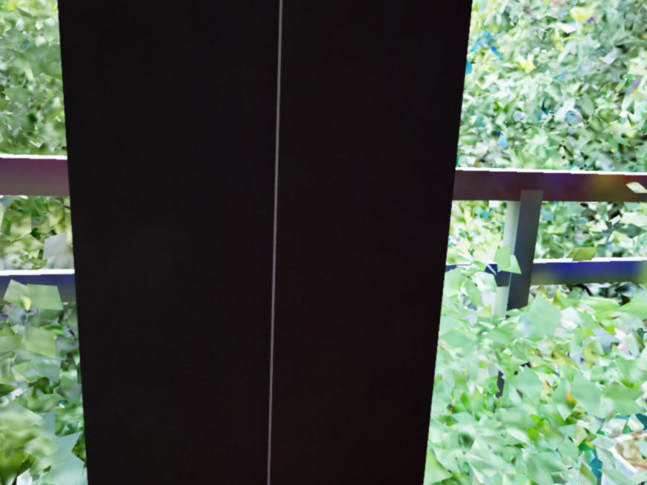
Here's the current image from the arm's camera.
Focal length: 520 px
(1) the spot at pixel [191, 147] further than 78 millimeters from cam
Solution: yes
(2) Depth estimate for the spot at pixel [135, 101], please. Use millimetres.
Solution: ~131 millimeters
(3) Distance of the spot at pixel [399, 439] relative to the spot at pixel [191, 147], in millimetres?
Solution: ~112 millimeters
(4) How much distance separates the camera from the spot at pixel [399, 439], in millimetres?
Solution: ~169 millimeters
